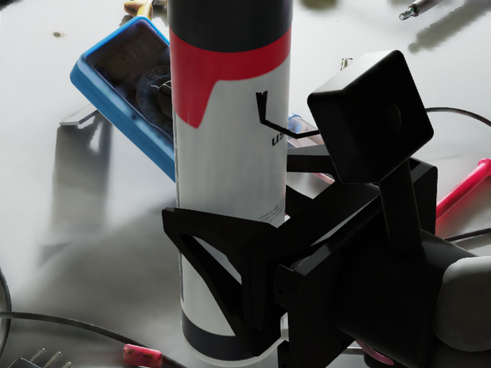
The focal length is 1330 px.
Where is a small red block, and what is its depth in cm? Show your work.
Position in the image: (130, 350)
Edge pixels: (123, 352), (161, 361)
Span in the image = sqrt((161 - 123)^2 + (361 - 352)^2) = 39 px
True span ≈ 2.3 cm
Distance from the camera = focal length * true span / span in the image = 1330 * 2.3 / 39 = 78.4 cm
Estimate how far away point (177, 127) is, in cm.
60.1
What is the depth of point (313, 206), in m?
0.59
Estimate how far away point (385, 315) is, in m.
0.56
